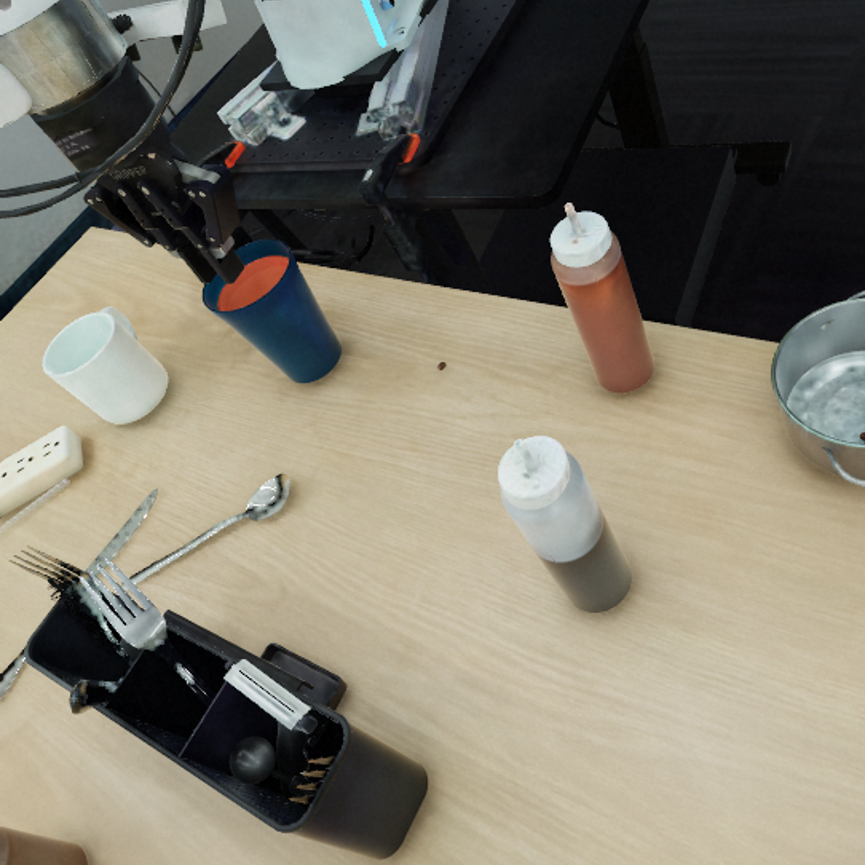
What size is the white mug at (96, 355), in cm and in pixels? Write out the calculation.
True span ~ 11.4 cm
Edge pixels: (67, 326), (151, 410)
Span in pixels = sqrt((151 - 67)**2 + (410 - 326)**2) = 119 px
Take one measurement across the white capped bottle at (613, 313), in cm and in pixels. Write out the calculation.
True span ~ 4.6 cm
Edge pixels: (576, 326), (638, 306)
Span in pixels = sqrt((638 - 576)**2 + (326 - 306)**2) = 65 px
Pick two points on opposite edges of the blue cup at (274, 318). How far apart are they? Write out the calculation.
True span ~ 7.2 cm
Edge pixels: (252, 344), (307, 283)
Span in pixels = sqrt((307 - 252)**2 + (344 - 283)**2) = 82 px
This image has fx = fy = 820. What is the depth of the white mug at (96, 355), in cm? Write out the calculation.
Depth = focal length * true span / span in pixels = 820 * 11.4 / 119 = 78.6 cm
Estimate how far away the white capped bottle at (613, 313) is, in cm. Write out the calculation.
Depth = focal length * true span / span in pixels = 820 * 4.6 / 65 = 58.0 cm
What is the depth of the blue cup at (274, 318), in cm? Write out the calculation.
Depth = focal length * true span / span in pixels = 820 * 7.2 / 82 = 72.0 cm
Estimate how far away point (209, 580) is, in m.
0.67
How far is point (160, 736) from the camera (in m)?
0.49
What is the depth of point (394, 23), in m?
0.91
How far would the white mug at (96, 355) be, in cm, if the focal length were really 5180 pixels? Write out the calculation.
Depth = focal length * true span / span in pixels = 5180 * 11.4 / 119 = 496.2 cm
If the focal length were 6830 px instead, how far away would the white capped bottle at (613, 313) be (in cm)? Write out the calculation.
Depth = focal length * true span / span in pixels = 6830 * 4.6 / 65 = 483.4 cm
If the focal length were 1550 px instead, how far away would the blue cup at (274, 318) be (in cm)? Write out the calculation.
Depth = focal length * true span / span in pixels = 1550 * 7.2 / 82 = 136.1 cm
